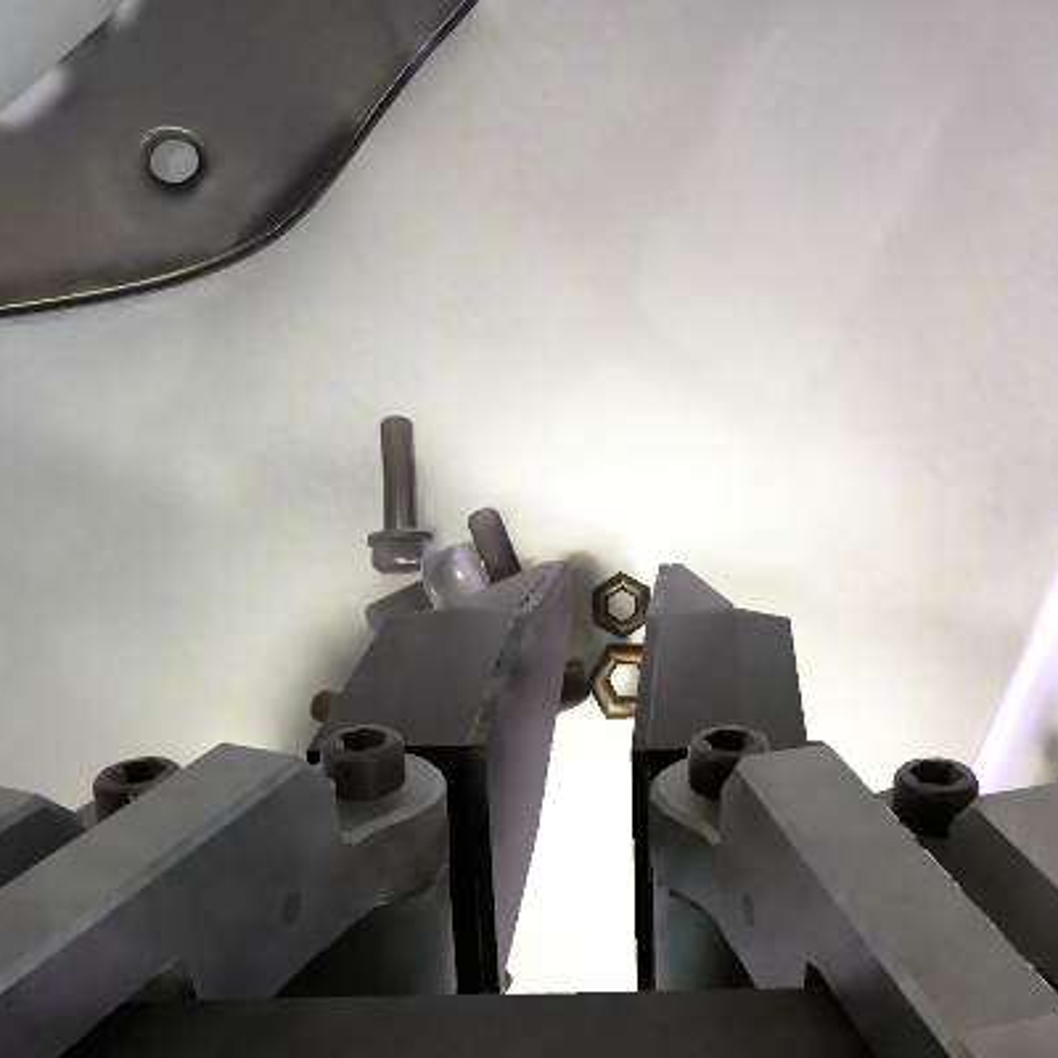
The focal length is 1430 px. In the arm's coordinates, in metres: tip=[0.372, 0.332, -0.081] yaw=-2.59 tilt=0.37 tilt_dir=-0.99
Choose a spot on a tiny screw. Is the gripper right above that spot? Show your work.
Tiny screw: pixel (506, 556)
Where the gripper would land: (620, 588)
Offset right in the picture: about -0.013 m
Offset up in the picture: about 0.003 m
Picture right, in the arm's axes = (cos(yaw), sin(yaw)) = (cos(-2.59), sin(-2.59)) = (-0.852, -0.524)
Picture up, in the arm's axes = (-sin(yaw), cos(yaw)) = (0.524, -0.852)
Move = offset right * picture right + offset up * picture up = -0.013 * (-0.852, -0.524) + 0.003 * (0.524, -0.852) = (0.013, 0.004) m
Target = tip + move = (0.372, 0.332) + (0.013, 0.004) = (0.385, 0.336) m
Length of the move = sqrt(0.013^2 + 0.004^2) = 0.014 m
Lined up (within 0.02 m)? 0.014 < 0.02, so yes
